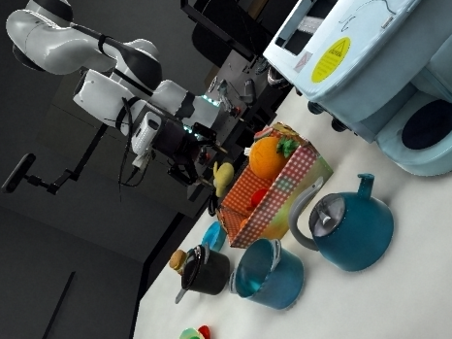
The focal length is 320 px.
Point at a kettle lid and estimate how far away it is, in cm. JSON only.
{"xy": [321, 217], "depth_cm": 45.7}
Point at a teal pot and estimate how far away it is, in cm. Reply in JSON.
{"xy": [271, 268], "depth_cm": 51.8}
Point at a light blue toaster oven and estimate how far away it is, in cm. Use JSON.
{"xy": [417, 80], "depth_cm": 43.3}
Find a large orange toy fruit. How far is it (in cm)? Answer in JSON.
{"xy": [266, 163], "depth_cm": 66.6}
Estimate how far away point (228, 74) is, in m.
1.798
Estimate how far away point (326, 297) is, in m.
0.497
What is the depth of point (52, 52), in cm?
74.1
